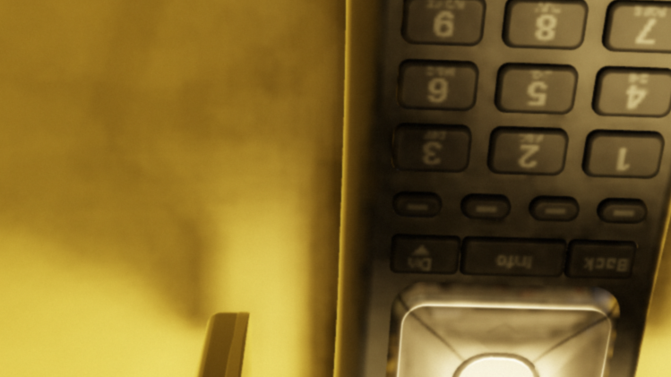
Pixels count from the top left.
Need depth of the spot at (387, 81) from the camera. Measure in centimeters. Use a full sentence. Looking through the camera, the spot at (387, 81) is about 13.7 cm away.
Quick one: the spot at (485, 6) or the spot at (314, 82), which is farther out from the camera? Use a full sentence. In this photo, of the spot at (314, 82) and the spot at (485, 6), the more distant one is the spot at (314, 82).
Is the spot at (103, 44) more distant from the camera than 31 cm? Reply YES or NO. NO.
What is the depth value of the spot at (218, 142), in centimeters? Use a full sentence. The photo places the spot at (218, 142) at a depth of 16.7 cm.
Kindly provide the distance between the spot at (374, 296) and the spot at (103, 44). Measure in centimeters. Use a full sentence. In the real scene, the spot at (374, 296) and the spot at (103, 44) are separated by 5.8 cm, point to point.
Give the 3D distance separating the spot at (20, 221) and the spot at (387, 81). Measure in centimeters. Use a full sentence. The spot at (387, 81) lies at a distance from the spot at (20, 221) of about 7.3 cm.
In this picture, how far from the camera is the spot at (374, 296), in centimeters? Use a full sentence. The distance between the lens and the spot at (374, 296) is 15.2 cm.
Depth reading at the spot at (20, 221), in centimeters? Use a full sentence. The range from the camera to the spot at (20, 221) is 17.2 cm.
